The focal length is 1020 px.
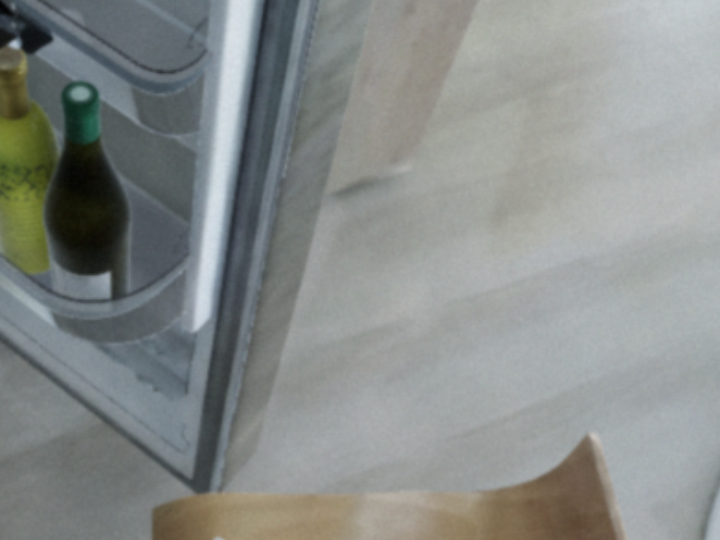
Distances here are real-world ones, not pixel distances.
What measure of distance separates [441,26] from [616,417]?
2.351 ft

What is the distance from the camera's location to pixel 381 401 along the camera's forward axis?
169.1cm

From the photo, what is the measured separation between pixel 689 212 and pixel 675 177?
0.09m

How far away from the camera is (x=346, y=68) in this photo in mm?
825

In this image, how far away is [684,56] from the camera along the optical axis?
2.33 meters

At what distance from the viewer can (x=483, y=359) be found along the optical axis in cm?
177.8

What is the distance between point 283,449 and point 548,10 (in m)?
1.26

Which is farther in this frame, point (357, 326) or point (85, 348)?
point (357, 326)

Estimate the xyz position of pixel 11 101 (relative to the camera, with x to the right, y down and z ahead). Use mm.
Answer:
(-274, -132, 783)

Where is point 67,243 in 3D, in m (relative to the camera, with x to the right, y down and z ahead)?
(-0.243, -0.022, 0.831)

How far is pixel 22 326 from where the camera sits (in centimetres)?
138.8

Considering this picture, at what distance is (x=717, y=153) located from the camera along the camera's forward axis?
217.7 cm

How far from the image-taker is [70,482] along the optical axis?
1507 mm

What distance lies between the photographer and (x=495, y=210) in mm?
1971

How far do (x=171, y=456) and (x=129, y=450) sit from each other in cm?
20.3

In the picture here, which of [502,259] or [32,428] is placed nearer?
[32,428]

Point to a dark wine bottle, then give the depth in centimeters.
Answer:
[94,259], 85.1 centimeters

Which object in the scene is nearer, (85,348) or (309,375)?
(85,348)
